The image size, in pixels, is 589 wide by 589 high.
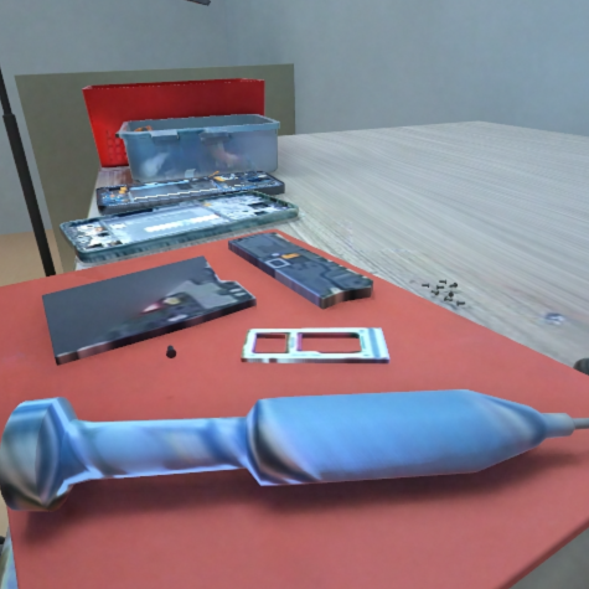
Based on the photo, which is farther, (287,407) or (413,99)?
(413,99)

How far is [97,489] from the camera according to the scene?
3.30 inches

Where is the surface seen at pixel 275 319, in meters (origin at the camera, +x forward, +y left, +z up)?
(0.140, 0.005, -0.007)

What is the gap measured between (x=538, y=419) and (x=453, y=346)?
4.1 cm

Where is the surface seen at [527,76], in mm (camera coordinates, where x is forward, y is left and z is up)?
(767, -352, 329)

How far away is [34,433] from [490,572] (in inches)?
2.72

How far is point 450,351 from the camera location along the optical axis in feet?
0.401

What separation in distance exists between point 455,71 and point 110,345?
38.21 inches

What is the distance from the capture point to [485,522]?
0.076 metres

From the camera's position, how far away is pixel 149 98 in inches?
22.03

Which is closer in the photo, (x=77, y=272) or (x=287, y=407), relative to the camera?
(x=287, y=407)

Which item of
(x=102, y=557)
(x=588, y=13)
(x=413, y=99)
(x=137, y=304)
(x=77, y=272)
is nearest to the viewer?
(x=102, y=557)

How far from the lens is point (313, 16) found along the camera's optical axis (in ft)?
5.103

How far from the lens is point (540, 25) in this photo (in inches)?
28.84

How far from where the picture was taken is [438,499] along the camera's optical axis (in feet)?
0.265

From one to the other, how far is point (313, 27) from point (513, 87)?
3.172 ft

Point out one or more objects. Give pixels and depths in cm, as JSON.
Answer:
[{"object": "dark phone module", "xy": [331, 285], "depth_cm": 15.1}, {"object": "dark phone cover", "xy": [68, 321], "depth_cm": 13.6}, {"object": "silver sim tray", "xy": [370, 354], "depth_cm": 11.9}, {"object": "blue screwdriver", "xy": [422, 435], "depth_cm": 7.8}]

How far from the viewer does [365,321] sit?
137mm
